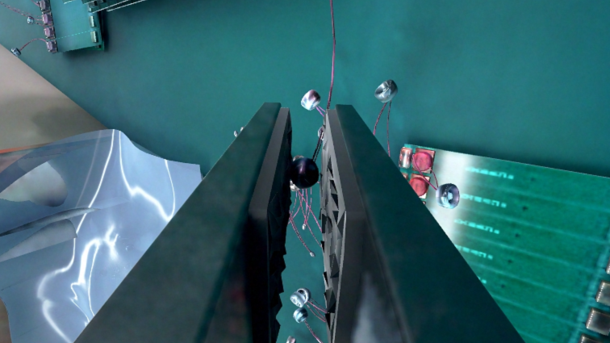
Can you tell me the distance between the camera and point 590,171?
109 millimetres

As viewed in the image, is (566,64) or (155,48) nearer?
(566,64)

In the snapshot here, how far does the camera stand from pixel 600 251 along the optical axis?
0.357 feet

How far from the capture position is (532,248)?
0.119 metres

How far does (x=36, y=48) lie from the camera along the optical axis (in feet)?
1.080

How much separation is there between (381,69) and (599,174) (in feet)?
0.284

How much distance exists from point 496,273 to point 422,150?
0.057 meters

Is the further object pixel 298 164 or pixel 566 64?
pixel 566 64

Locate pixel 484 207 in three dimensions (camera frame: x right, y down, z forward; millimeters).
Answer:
(70, 14, 125)

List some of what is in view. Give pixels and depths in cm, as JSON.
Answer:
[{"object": "small wired component", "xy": [308, 169], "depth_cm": 7.4}]

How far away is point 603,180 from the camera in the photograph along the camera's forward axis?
105mm

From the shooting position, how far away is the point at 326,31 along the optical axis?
0.499ft

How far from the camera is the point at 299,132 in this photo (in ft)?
0.563

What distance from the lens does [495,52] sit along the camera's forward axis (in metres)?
0.117

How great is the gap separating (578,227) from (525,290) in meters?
0.031

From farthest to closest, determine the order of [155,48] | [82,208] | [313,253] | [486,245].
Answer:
1. [82,208]
2. [155,48]
3. [313,253]
4. [486,245]

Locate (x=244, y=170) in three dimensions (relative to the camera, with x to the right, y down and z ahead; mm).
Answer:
(-8, 0, 40)
